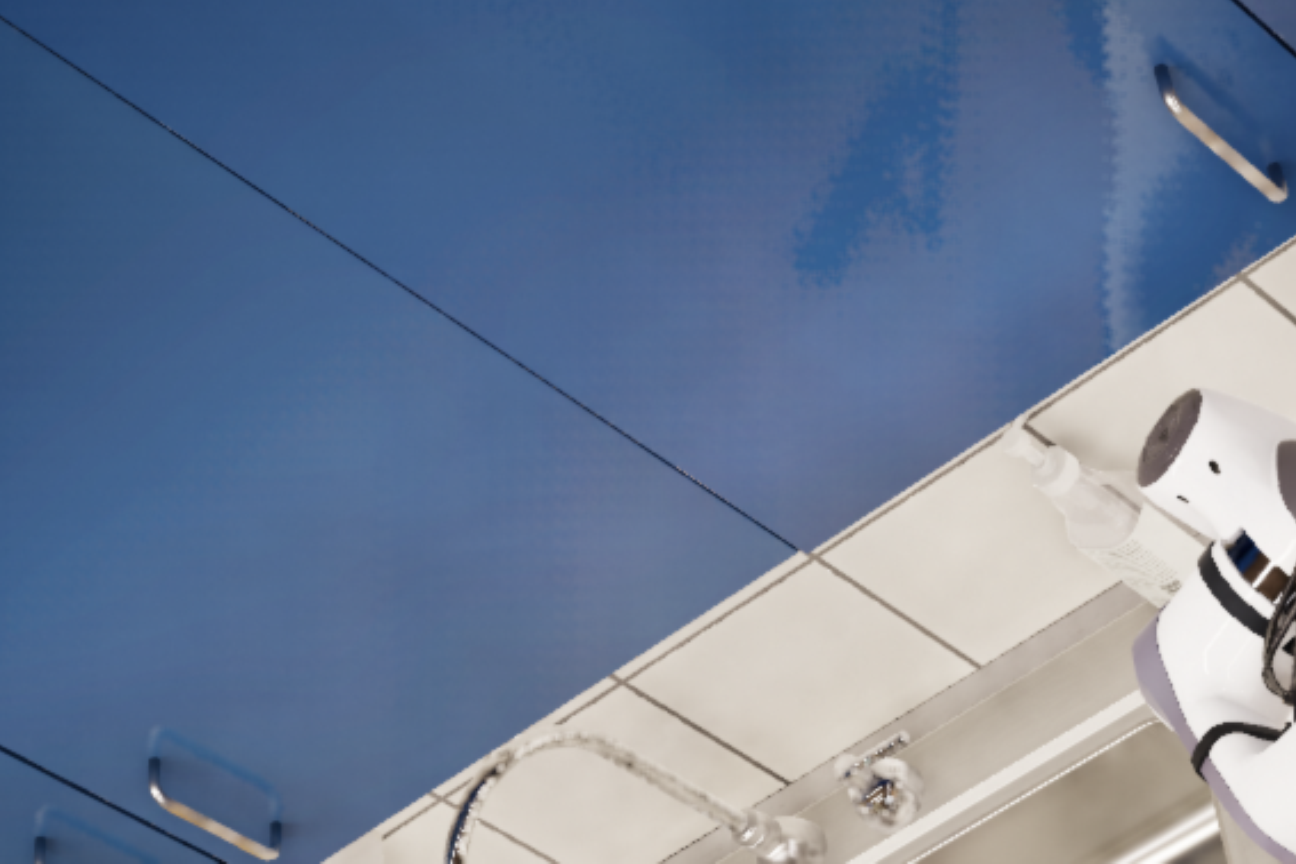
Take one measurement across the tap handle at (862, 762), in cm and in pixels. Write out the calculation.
Physical size ≈ 5.1 cm
Opposite edges: (842, 783), (887, 738)
Size in the image = √((887 − 842)² + (783 − 738)²) = 64 px
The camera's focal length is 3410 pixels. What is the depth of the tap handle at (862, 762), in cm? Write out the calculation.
Distance = focal length × physical size ÷ size in the image = 3410 × 5.1 ÷ 64 = 271.7 cm
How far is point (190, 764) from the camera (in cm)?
213.2
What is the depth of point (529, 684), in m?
2.100
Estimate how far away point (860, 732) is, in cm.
276.3
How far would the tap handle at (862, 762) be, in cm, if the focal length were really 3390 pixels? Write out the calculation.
Distance = focal length × physical size ÷ size in the image = 3390 × 5.1 ÷ 64 = 270.1 cm
